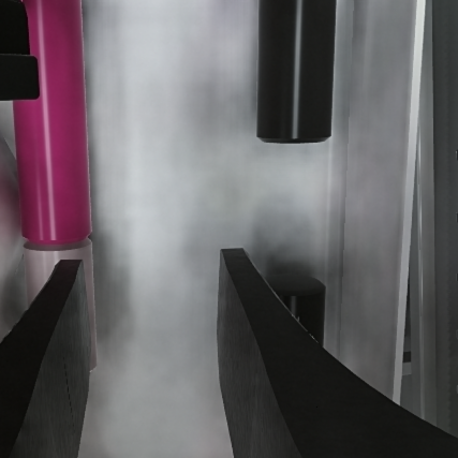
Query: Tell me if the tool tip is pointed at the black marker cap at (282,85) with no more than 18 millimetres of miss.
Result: No
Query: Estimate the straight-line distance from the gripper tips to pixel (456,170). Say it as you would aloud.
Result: Three hundred fifty-three millimetres
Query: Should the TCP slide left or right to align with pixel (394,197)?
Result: Right
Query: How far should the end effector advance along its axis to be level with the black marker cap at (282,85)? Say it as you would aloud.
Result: Twenty-eight millimetres
